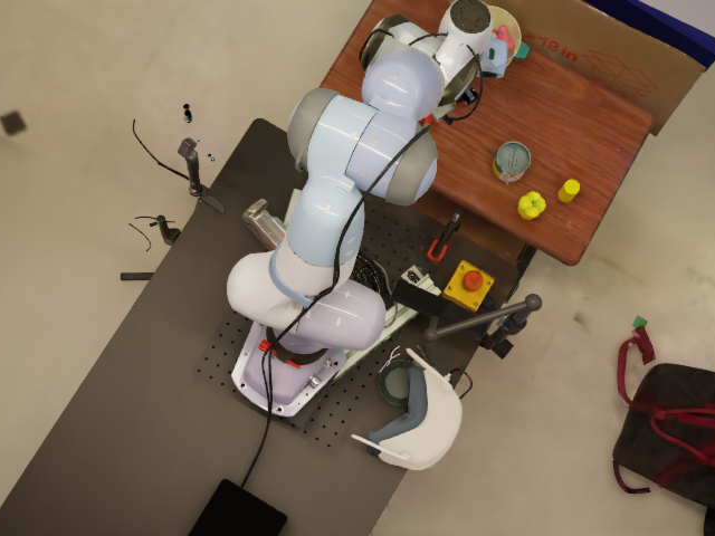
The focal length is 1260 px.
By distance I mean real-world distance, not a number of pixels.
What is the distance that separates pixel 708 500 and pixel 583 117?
97.7cm

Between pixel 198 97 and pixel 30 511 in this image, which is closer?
pixel 30 511

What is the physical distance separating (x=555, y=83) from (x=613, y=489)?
110.9 centimetres

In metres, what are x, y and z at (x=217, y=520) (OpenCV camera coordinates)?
(-0.251, 0.453, 2.253)

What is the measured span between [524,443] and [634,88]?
99.8cm

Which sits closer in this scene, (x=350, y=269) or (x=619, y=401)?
(x=350, y=269)

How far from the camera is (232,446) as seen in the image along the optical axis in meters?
2.333

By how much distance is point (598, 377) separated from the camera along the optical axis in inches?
123.08

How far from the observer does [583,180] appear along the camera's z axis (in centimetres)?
243.3

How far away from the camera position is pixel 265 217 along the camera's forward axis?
2.342 meters

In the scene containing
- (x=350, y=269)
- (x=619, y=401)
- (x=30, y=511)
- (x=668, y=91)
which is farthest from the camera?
(x=619, y=401)

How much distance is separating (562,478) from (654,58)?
1.145 meters

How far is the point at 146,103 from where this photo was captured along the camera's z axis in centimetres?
321.6

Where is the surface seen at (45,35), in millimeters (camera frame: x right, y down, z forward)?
(-803, -599, 3241)

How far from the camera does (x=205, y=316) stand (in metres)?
2.382

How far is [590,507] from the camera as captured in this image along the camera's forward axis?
3057 mm

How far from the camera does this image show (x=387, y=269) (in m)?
2.411
